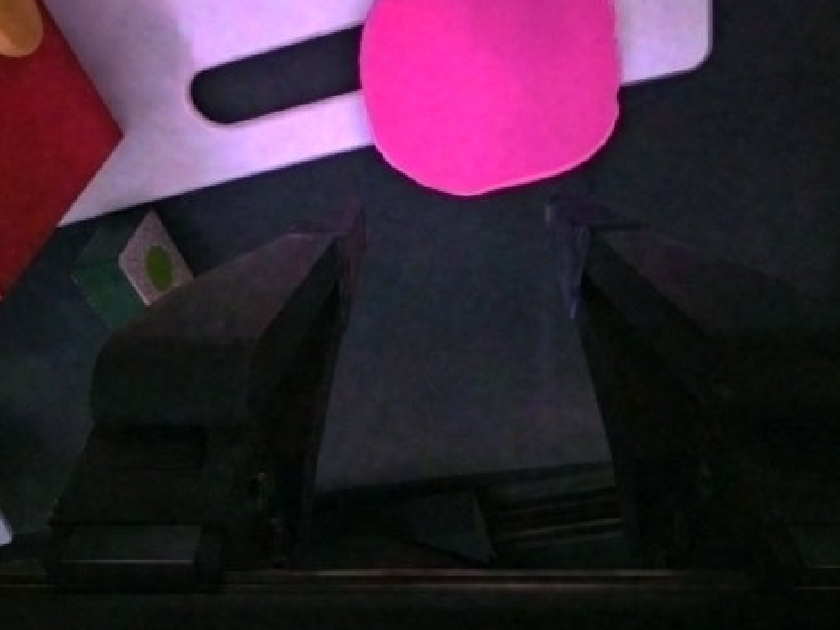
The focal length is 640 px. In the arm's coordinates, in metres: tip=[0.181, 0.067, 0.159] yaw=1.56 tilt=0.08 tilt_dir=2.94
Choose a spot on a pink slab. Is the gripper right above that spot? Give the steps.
Pink slab: at (443, 74)
Going straight down, the gripper lands at: (443, 82)
Offset right in the image ≈ 0.000 m
Offset up in the image ≈ 0.003 m
Image right, in the arm's axes = (cos(yaw), sin(yaw)) = (cos(1.56), sin(1.56)) = (0.011, 1.000)
Image up, in the arm's axes = (-sin(yaw), cos(yaw)) = (-1.000, 0.011)
Move = offset right * image right + offset up * image up = 0.000 * (0.011, 1.000) + 0.003 * (-1.000, 0.011) = (-0.003, 0.000) m
New position = tip + move = (0.181, 0.067) + (-0.003, 0.000) = (0.178, 0.067) m
Length of the move = sqrt((-0.003)^2 + 0.000^2) = 0.003 m
Lined up (within 0.02 m)? 0.003 < 0.02, so yes
